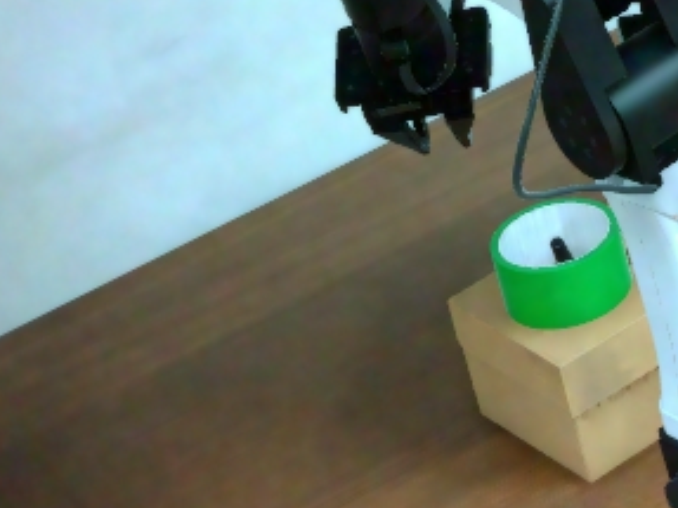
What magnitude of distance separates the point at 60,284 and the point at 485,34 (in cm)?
61.0

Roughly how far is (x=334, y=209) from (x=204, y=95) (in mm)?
141

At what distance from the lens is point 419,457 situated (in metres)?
2.38

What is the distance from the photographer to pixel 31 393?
2574mm

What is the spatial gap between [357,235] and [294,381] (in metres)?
0.19

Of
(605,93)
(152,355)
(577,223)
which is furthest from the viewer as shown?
(152,355)

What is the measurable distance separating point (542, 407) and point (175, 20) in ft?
1.66

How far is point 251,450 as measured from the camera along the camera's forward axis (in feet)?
7.99

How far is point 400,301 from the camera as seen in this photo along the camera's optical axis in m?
2.55

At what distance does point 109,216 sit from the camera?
8.731 feet

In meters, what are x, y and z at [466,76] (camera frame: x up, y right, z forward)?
(0.114, 0.082, 2.153)

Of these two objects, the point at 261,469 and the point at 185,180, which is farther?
the point at 185,180

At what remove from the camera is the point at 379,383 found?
2.47 m

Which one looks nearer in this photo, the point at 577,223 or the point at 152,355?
the point at 577,223

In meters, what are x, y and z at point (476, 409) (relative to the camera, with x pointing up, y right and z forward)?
(-0.112, 0.099, 2.407)

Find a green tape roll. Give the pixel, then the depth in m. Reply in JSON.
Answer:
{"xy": [582, 294], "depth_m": 2.270}

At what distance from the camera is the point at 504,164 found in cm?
268.3

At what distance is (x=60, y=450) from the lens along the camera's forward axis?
2.50m
